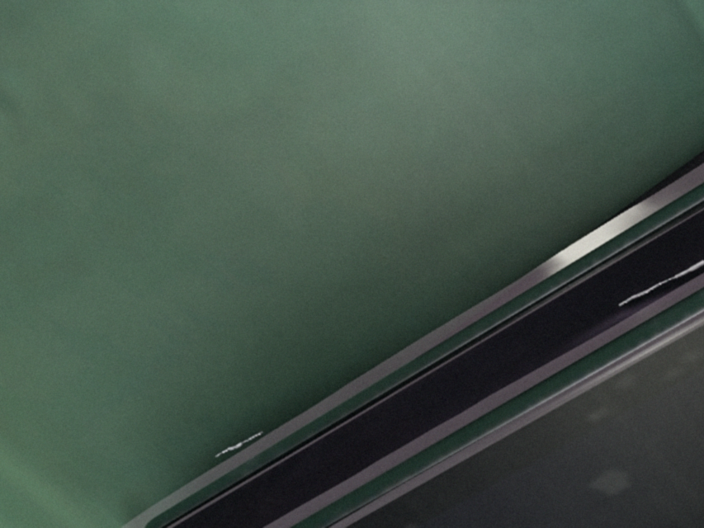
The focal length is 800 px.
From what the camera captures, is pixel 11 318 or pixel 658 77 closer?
pixel 658 77

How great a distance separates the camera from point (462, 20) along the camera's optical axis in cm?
17.0

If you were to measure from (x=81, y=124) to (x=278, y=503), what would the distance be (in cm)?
9.7

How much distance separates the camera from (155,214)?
0.191 m

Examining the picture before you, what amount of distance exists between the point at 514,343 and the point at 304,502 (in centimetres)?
5.8

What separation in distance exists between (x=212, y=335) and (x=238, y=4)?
0.273 ft

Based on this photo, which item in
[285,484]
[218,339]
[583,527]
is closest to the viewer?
[583,527]

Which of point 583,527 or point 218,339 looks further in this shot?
point 218,339

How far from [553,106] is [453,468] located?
82 mm

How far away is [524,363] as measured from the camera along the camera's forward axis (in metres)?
0.164

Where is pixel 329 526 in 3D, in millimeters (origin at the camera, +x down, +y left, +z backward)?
(54, 5, -164)

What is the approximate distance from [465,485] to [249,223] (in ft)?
0.258

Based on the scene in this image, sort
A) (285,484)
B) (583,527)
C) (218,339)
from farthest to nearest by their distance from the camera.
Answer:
(218,339) > (285,484) > (583,527)

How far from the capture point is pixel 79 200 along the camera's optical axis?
189mm

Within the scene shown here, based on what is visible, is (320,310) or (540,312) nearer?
(540,312)

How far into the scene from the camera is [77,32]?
0.562 ft

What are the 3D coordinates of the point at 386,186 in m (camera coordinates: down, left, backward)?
(-0.018, -0.008, -0.187)

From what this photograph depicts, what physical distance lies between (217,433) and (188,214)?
0.066 meters

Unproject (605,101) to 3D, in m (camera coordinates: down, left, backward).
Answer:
(-0.036, -0.056, -0.179)

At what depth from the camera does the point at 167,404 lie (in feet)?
0.709

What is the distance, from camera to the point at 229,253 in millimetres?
195

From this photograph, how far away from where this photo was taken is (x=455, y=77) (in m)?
0.176

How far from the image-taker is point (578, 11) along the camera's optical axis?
17.0 centimetres
